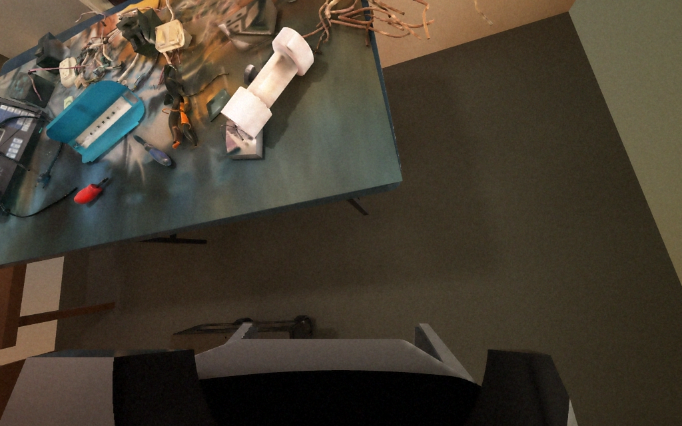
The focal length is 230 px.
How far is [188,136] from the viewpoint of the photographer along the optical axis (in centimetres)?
50.5

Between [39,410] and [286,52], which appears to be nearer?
[39,410]

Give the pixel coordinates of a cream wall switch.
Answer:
(169, 33)

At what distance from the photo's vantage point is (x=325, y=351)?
0.068 feet

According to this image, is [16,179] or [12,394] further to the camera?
[16,179]

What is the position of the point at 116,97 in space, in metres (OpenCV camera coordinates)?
(-0.556, -0.286, 0.570)

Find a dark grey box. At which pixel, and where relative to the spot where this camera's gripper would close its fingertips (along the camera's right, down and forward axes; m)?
(21, 83), offset (-0.954, -0.445, 0.584)

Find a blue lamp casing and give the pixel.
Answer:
[107, 104]

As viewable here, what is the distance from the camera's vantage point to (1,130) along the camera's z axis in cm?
64.2

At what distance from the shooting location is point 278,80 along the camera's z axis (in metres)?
0.415

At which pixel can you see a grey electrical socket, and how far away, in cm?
(248, 26), 47.7 cm

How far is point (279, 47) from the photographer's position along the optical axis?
409 mm

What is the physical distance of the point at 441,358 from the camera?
0.082 metres

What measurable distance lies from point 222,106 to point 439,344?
1.931 feet

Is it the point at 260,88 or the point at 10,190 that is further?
the point at 10,190

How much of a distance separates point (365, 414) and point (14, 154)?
1.137 meters

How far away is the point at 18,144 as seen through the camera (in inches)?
25.88

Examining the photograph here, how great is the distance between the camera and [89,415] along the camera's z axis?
11 millimetres

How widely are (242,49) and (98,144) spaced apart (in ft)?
1.500

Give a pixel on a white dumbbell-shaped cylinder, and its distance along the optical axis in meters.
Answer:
(246,108), 0.398 meters

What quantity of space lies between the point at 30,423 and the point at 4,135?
1.146m

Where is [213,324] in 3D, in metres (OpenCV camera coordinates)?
(-0.539, 0.472, 0.973)
